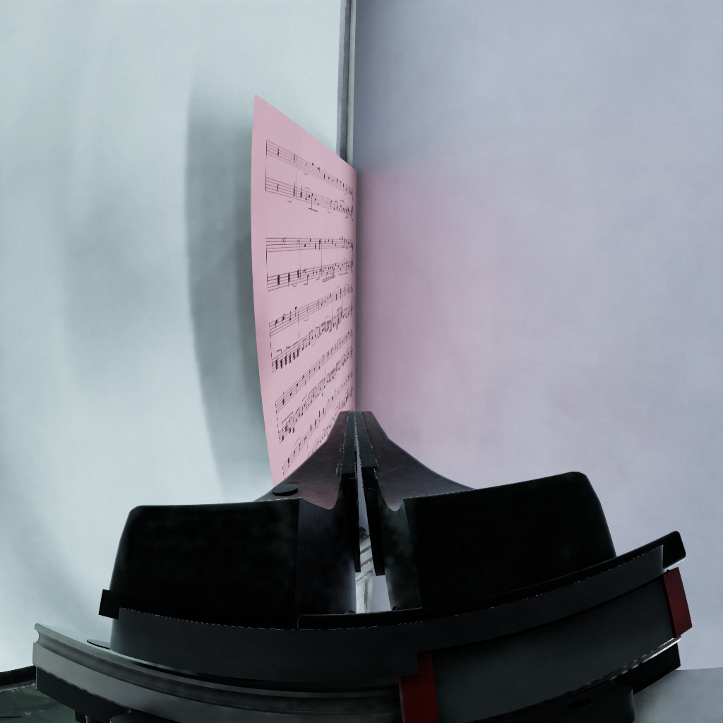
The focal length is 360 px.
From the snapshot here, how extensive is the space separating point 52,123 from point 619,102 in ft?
1.144

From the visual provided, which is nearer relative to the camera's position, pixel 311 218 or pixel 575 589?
pixel 575 589

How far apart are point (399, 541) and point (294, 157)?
0.206 meters

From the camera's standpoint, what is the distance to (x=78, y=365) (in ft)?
0.580

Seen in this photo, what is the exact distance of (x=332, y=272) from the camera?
27.9cm

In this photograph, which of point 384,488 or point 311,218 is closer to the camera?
point 384,488

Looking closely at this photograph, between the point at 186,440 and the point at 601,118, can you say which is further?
the point at 186,440

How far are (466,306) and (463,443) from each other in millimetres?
120

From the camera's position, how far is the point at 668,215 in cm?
14.2

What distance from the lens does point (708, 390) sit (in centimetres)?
14.2

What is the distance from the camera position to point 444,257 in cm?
27.6

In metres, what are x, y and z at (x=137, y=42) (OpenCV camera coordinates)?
(-0.148, -0.212, 0.133)

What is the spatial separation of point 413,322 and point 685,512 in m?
0.275

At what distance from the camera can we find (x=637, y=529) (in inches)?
7.32

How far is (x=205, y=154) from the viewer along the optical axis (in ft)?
0.652

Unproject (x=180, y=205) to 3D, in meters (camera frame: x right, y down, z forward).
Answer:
(-0.119, -0.103, 0.199)

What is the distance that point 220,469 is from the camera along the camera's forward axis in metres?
0.268

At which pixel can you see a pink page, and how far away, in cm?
(311, 216), 22.3 cm
